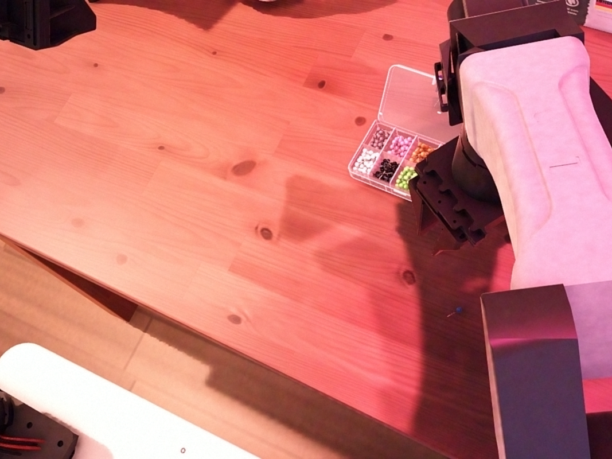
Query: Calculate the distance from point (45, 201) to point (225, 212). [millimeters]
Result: 225
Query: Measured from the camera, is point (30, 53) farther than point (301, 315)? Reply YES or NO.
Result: YES.
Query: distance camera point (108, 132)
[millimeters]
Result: 882
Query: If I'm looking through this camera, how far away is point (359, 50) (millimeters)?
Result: 850
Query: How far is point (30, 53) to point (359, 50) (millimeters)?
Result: 437
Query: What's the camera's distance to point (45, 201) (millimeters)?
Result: 861
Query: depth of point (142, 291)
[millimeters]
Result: 784
